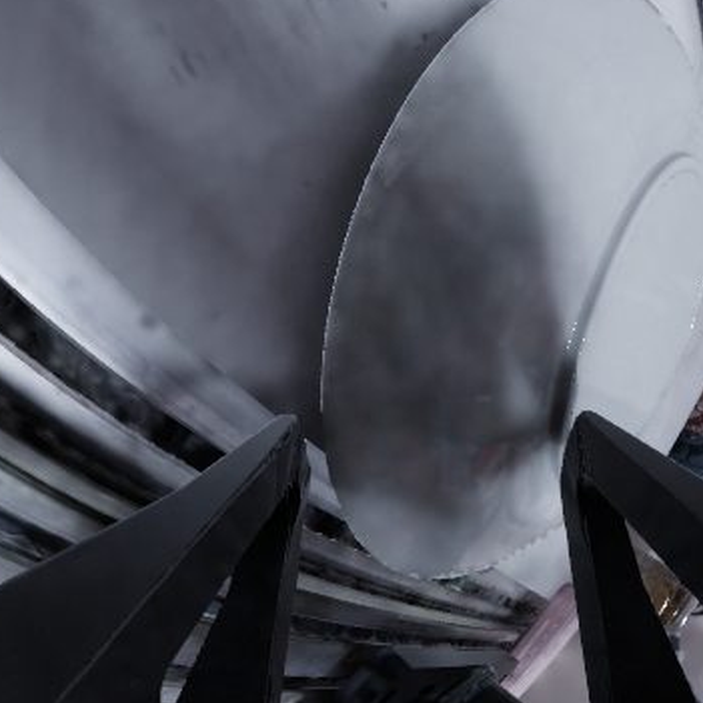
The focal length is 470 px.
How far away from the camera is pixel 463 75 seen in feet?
0.189

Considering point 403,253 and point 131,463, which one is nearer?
point 403,253

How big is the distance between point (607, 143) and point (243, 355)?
0.076m

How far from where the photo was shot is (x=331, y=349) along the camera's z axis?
2.65 inches

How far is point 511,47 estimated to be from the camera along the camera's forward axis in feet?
0.189

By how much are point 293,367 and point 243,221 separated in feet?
0.103

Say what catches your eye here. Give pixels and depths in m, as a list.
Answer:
- white plate [563,173]: 0.064 m

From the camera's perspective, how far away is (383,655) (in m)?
0.146

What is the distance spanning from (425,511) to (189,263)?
0.202 ft

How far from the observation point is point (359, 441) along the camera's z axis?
0.074m

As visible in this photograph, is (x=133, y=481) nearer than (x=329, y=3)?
No

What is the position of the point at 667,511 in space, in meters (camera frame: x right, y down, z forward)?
(0.037, 0.020, 0.045)

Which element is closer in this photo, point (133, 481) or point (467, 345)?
point (467, 345)

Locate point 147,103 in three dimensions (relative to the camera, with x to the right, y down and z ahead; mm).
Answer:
(-32, -36, 59)

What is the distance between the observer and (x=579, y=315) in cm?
7.7

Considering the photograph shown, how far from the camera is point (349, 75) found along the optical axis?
2.93 inches

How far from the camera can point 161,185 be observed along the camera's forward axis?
66 millimetres

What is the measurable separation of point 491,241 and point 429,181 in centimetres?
1.3
